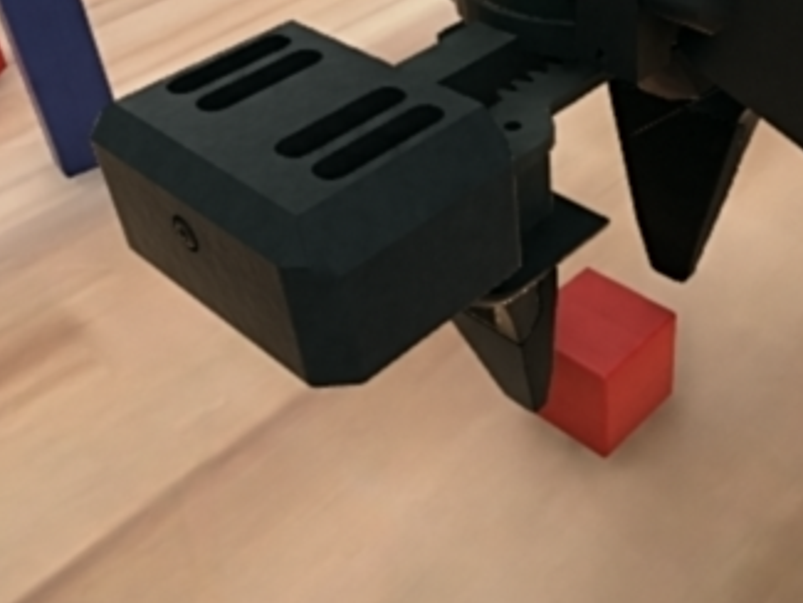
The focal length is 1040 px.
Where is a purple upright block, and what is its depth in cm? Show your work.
Location: (77, 92)
Edge pixels: (22, 79), (98, 50)
Apparent span = sqrt((98 - 22)^2 + (79 - 50)^2) = 81 px
Real span: about 2.7 cm
Depth = focal length * real span / apparent span = 1040 * 2.7 / 81 = 34.7 cm
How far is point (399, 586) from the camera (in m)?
0.237
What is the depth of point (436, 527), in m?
0.249
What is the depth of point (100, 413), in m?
0.285
